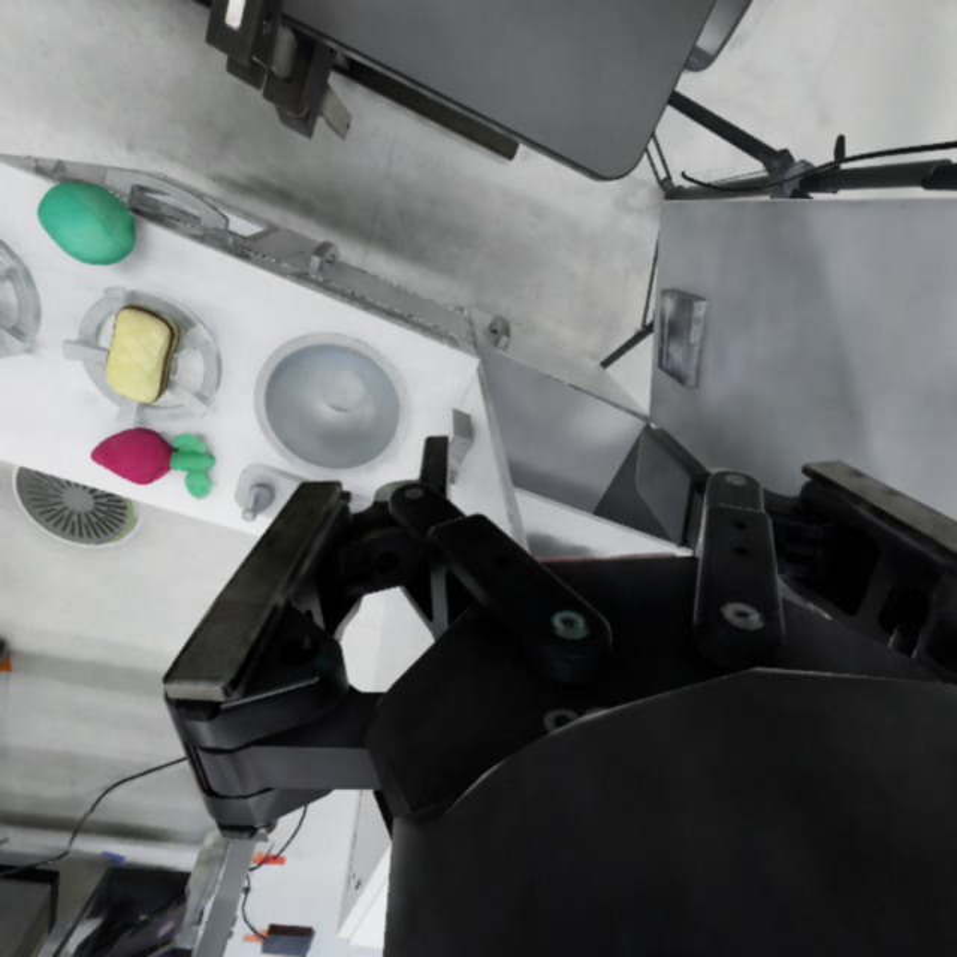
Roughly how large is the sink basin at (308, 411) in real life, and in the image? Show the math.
Physical span: about 16.4 cm
Edges: (254, 404), (408, 404)
Apparent span = 408 - 254 = 154 px
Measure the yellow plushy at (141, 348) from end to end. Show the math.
Physical span: about 8.5 cm
Edges: (129, 397), (152, 309)
Apparent span = sqrt((152 - 129)^2 + (397 - 309)^2) = 91 px
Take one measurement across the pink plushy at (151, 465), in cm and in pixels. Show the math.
Physical span: about 5.8 cm
Edges: (147, 484), (159, 433)
Apparent span = sqrt((159 - 147)^2 + (484 - 433)^2) = 52 px
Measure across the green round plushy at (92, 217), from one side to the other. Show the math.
Physical span: about 6.4 cm
Edges: (64, 251), (113, 193)
Apparent span = sqrt((113 - 64)^2 + (251 - 193)^2) = 76 px
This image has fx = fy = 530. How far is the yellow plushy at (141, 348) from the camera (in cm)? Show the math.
Depth = focal length * physical span / apparent span = 530 * 8.5 / 91 = 49.5 cm
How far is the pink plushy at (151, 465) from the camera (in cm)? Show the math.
Depth = focal length * physical span / apparent span = 530 * 5.8 / 52 = 59.1 cm
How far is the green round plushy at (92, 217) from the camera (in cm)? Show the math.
Depth = focal length * physical span / apparent span = 530 * 6.4 / 76 = 44.6 cm
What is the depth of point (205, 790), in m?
0.08
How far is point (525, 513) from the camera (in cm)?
40.2
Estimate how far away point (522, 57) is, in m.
0.24
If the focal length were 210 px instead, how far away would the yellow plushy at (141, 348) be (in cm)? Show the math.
Depth = focal length * physical span / apparent span = 210 * 8.5 / 91 = 19.6 cm
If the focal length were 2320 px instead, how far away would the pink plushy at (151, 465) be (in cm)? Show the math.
Depth = focal length * physical span / apparent span = 2320 * 5.8 / 52 = 258.8 cm
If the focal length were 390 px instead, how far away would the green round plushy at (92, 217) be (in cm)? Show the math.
Depth = focal length * physical span / apparent span = 390 * 6.4 / 76 = 32.8 cm
